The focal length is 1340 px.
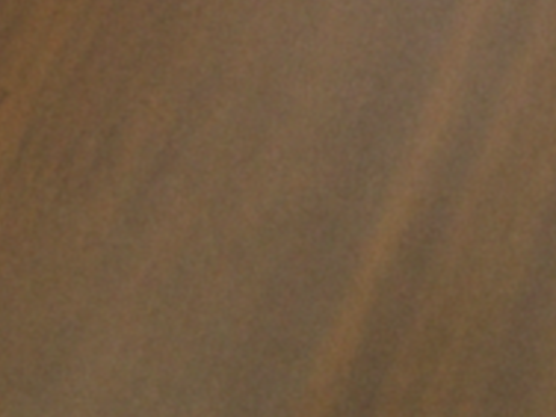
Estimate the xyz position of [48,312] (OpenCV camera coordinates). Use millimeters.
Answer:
(-39, 18, 226)

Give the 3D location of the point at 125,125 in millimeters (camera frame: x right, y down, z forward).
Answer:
(-27, -14, 235)

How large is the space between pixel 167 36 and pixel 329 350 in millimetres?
63

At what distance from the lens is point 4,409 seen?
0.728 ft

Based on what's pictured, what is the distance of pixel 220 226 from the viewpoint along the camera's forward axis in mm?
231

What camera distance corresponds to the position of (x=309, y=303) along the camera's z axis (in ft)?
0.745

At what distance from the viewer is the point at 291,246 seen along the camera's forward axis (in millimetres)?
230

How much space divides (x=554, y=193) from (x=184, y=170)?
64 millimetres

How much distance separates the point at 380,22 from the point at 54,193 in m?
0.065

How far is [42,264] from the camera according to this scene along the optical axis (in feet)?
0.750

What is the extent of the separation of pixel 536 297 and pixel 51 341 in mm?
83

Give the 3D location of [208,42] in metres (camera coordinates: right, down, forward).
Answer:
(-0.012, -0.029, 0.239)

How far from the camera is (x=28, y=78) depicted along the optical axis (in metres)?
0.237

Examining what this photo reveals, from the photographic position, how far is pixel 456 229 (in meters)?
0.231

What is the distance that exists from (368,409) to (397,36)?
0.067 metres

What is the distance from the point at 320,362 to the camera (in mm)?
224

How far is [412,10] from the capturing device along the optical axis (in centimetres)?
24.1
